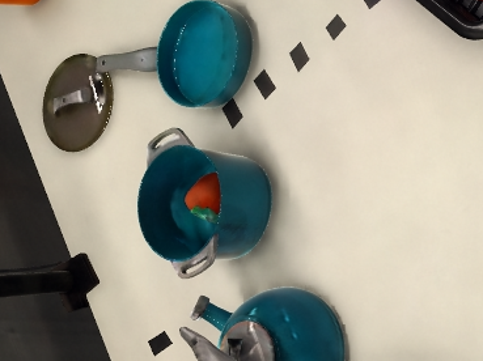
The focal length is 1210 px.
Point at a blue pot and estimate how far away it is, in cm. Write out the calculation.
Location: (166, 174)
Edge pixels: (140, 185), (260, 237)
Apparent span = √((260 - 140)² + (237 - 185)²) = 131 px
Physical span ≈ 13.3 cm
Distance = focal length × physical span / apparent span = 1210 × 13.3 / 131 = 122.8 cm
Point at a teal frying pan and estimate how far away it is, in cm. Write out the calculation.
Location: (187, 52)
Edge pixels: (163, 88), (199, 0)
Apparent span = √((199 - 163)² + (88 - 0)²) = 95 px
Physical span ≈ 10.2 cm
Distance = focal length × physical span / apparent span = 1210 × 10.2 / 95 = 129.9 cm
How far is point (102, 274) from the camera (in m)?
1.343
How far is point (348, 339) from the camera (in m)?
1.144
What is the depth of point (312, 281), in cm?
117.6
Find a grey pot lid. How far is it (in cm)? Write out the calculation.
Location: (68, 89)
Edge pixels: (71, 151), (84, 53)
Apparent span = √((84 - 71)² + (151 - 53)²) = 99 px
Physical span ≈ 11.3 cm
Distance = focal length × physical span / apparent span = 1210 × 11.3 / 99 = 138.1 cm
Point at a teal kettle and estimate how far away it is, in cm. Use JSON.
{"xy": [309, 319], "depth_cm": 113.0}
